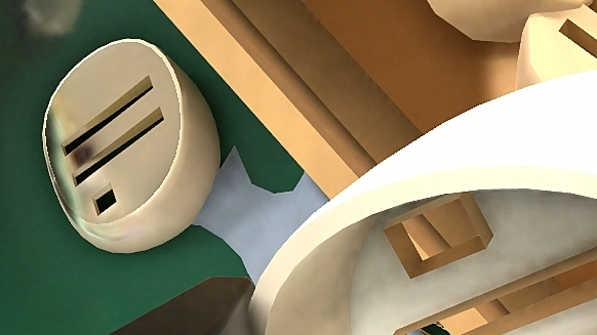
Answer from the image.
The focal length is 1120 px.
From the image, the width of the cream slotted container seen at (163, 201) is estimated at five centimetres.
